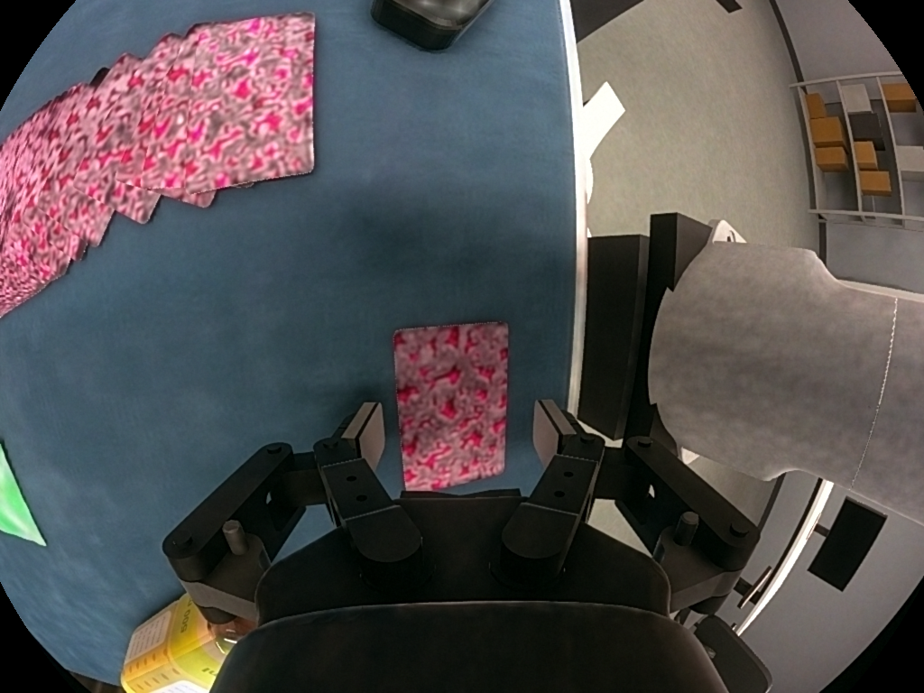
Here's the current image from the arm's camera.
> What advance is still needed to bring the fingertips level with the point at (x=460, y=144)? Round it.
1 inch
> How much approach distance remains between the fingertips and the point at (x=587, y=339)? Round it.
4 inches
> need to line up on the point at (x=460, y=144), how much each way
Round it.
0 inches to the right and 5 inches up
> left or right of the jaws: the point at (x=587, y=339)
Right
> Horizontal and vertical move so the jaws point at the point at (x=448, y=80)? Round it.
0 inches to the left and 6 inches up
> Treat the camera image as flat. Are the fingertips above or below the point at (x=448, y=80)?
Below
